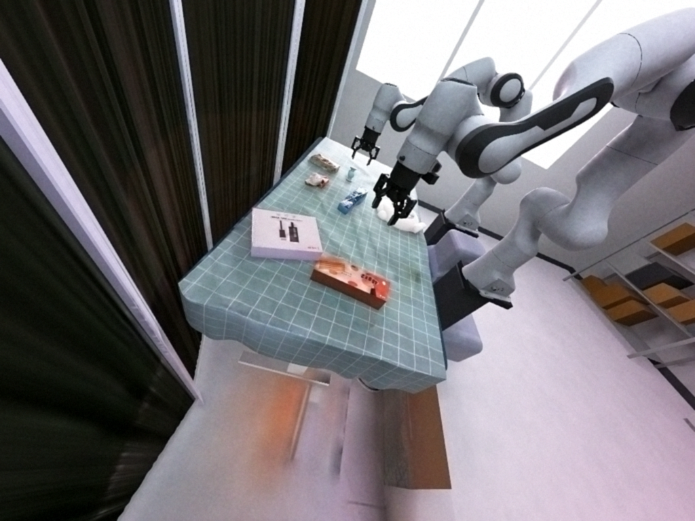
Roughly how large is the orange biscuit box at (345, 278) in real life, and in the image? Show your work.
Real size ≈ 21.8 cm
Edge pixels: (315, 265), (387, 297)
Apparent size = √((387 − 315)² + (297 − 265)²) = 79 px
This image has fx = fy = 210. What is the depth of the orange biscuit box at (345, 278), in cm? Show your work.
Depth = focal length × real size / apparent size = 210 × 21.8 / 79 = 57.9 cm
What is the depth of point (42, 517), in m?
0.31
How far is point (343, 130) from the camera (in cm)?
264.0
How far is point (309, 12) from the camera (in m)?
1.07
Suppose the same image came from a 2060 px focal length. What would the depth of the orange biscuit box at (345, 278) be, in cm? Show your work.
Depth = focal length × real size / apparent size = 2060 × 21.8 / 79 = 568.5 cm
